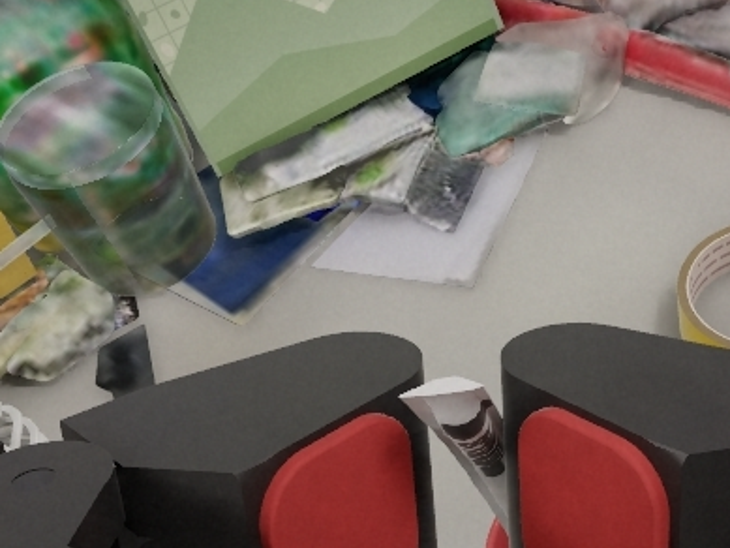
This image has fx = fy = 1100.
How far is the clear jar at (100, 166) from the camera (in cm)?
61.2
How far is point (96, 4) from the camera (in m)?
0.659
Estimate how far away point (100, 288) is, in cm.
65.4
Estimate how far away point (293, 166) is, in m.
0.661
